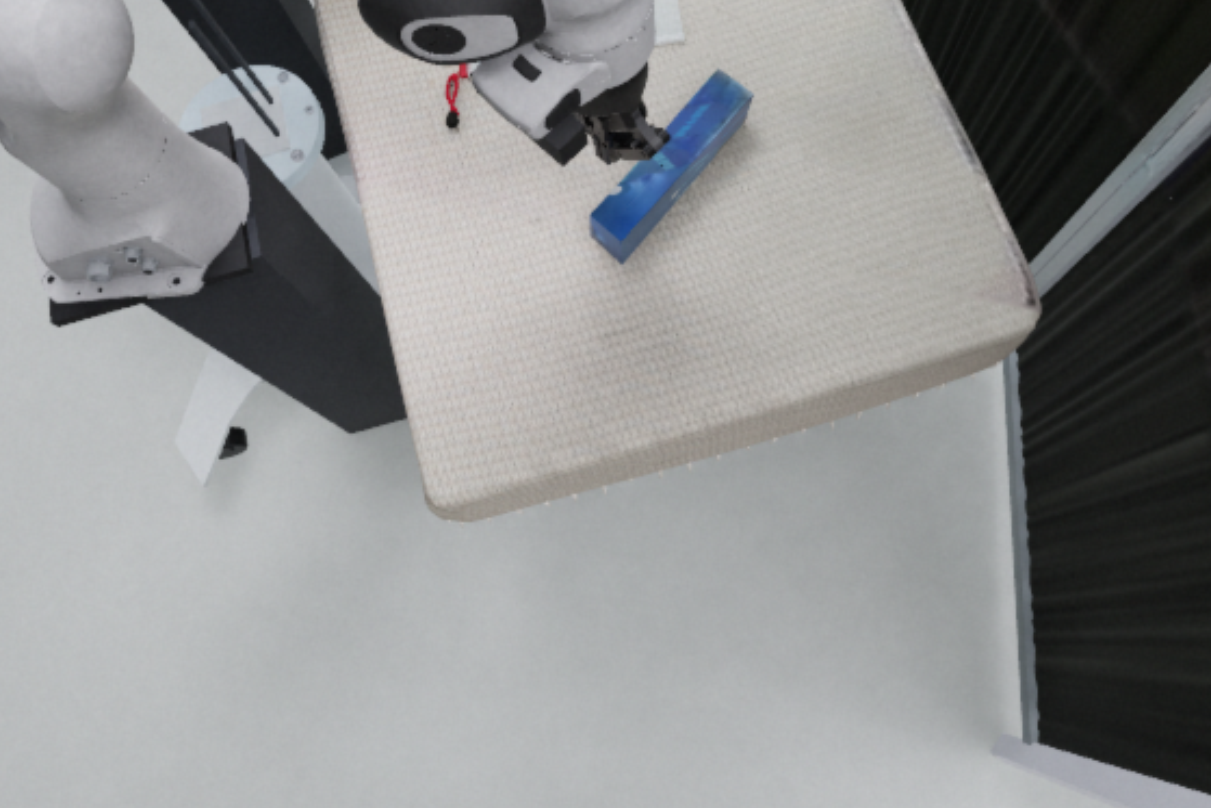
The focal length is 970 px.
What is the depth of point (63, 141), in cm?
74.3
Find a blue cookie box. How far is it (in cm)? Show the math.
Pixel: (724, 107)
Opposite edges: (600, 246), (739, 84)
Size in the image = sqrt((739 - 600)^2 + (246 - 84)^2) = 213 px
True size ≈ 20.2 cm
Depth = focal length * true size / size in the image = 970 * 20.2 / 213 = 92.0 cm
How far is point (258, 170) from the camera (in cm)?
104.7
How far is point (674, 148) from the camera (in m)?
0.905
